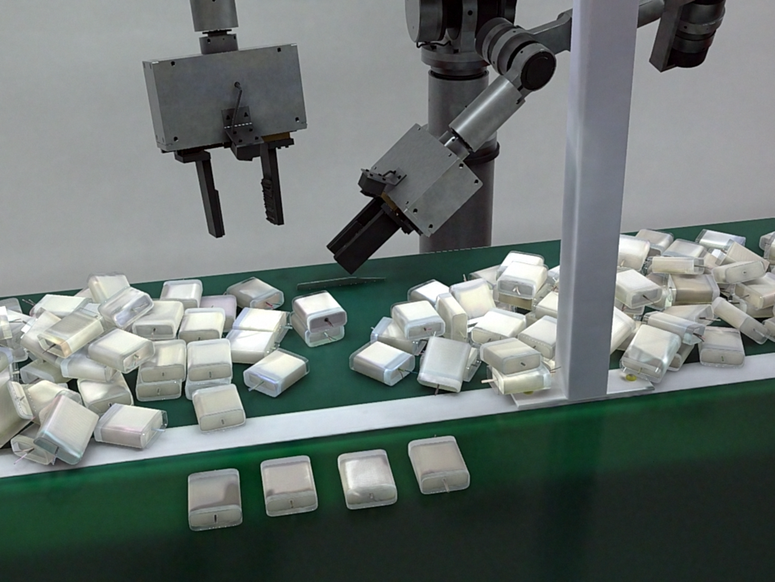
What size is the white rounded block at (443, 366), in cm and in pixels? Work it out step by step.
Real size ≈ 6.1 cm
Opposite edges: (435, 395), (452, 334)
Size in the image = sqrt((452 - 435)^2 + (395 - 334)^2) = 63 px
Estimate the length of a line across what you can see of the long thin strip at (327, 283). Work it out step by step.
Real size ≈ 9.2 cm
Opposite edges: (296, 287), (374, 277)
Size in the image = sqrt((374 - 296)^2 + (287 - 277)^2) = 79 px
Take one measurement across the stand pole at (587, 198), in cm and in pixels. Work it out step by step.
Real size ≈ 5.2 cm
Opposite edges: (563, 197), (622, 200)
Size in the image = sqrt((622 - 563)^2 + (200 - 197)^2) = 59 px
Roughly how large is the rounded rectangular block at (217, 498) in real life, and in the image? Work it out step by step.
Real size ≈ 4.1 cm
Opposite edges: (188, 501), (240, 497)
Size in the image = sqrt((240 - 188)^2 + (501 - 497)^2) = 52 px
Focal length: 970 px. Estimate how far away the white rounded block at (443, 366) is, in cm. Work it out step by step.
Distance from the camera = focal length * real size / size in the image = 970 * 6.1 / 63 = 93.9 cm
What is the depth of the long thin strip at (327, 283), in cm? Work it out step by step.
Distance from the camera = focal length * real size / size in the image = 970 * 9.2 / 79 = 113.0 cm
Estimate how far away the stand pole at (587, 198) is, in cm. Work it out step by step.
Distance from the camera = focal length * real size / size in the image = 970 * 5.2 / 59 = 85.5 cm
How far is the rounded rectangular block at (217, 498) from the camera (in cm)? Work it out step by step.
Distance from the camera = focal length * real size / size in the image = 970 * 4.1 / 52 = 76.5 cm
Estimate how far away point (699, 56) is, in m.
1.250
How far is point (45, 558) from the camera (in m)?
0.743
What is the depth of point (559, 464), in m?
0.833
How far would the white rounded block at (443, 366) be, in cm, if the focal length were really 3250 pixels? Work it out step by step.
Distance from the camera = focal length * real size / size in the image = 3250 * 6.1 / 63 = 314.7 cm
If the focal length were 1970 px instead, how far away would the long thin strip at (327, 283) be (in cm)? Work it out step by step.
Distance from the camera = focal length * real size / size in the image = 1970 * 9.2 / 79 = 229.4 cm
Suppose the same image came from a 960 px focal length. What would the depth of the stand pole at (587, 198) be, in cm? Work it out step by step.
Distance from the camera = focal length * real size / size in the image = 960 * 5.2 / 59 = 84.6 cm
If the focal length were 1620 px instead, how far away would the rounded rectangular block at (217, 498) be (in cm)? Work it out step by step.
Distance from the camera = focal length * real size / size in the image = 1620 * 4.1 / 52 = 127.7 cm
